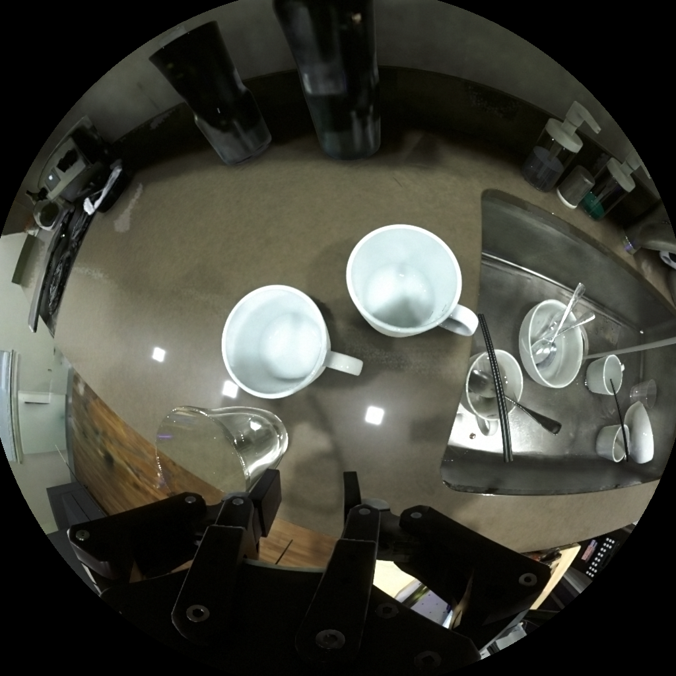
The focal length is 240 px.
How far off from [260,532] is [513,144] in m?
0.563

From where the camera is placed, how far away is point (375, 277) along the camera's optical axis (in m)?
0.240

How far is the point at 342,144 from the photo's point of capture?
0.251m

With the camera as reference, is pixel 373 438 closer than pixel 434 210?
Yes

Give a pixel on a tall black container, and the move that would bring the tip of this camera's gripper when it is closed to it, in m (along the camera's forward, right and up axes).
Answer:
[353, 132], offset (0.112, 0.034, 0.341)

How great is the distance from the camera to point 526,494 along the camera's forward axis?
0.186 meters

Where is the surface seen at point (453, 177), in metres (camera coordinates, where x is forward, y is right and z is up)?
(0.259, 0.161, 0.223)

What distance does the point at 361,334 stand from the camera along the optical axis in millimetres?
243

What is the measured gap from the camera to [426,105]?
0.247m

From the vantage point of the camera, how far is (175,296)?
0.289 m

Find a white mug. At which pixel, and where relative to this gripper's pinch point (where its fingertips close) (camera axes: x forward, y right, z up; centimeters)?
(259, 332), offset (11.8, -6.4, 8.7)

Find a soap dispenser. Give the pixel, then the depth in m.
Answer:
(537, 165), 0.204 m

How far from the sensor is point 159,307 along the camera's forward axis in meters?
0.291

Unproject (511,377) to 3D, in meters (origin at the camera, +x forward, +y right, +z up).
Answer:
(0.332, 0.292, -0.067)

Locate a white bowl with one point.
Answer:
(558, 354)

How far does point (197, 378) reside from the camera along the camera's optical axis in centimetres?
26.3

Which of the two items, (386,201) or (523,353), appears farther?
(523,353)

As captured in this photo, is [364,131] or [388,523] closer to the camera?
[388,523]

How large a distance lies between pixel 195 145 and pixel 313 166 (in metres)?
0.353

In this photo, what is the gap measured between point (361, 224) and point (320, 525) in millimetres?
350

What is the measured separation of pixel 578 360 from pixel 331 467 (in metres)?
0.495
